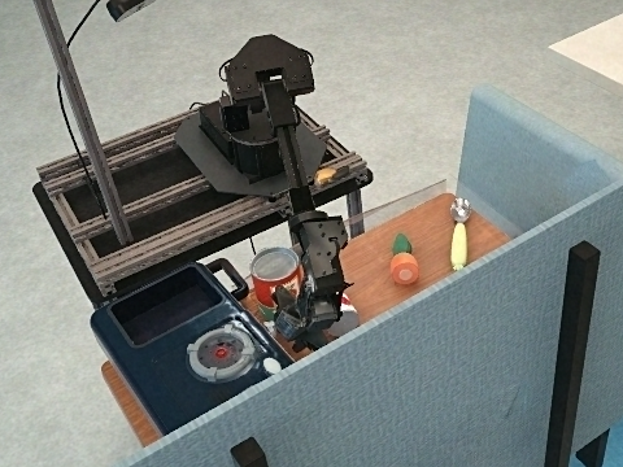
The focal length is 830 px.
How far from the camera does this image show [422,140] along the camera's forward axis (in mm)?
2612

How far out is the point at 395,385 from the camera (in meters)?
0.74

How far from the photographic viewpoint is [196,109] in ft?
5.00

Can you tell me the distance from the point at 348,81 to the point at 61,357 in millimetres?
1428

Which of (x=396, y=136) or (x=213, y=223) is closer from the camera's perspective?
(x=213, y=223)

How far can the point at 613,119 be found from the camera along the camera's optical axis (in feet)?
8.46

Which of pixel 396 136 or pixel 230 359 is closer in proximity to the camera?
pixel 230 359

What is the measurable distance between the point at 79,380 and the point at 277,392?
1481mm

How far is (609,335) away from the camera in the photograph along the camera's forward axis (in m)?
0.93

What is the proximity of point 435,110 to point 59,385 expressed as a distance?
1.47 metres

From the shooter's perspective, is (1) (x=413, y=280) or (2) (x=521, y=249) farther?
(1) (x=413, y=280)

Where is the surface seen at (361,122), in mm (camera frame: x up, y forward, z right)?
(368, 2731, 166)

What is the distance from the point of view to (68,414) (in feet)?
6.37

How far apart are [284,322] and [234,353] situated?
9.9 cm

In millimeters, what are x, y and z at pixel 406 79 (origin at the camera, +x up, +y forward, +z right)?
(543, 2906, 337)

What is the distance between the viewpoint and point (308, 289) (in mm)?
913

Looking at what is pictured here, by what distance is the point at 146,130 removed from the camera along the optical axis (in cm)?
149.7
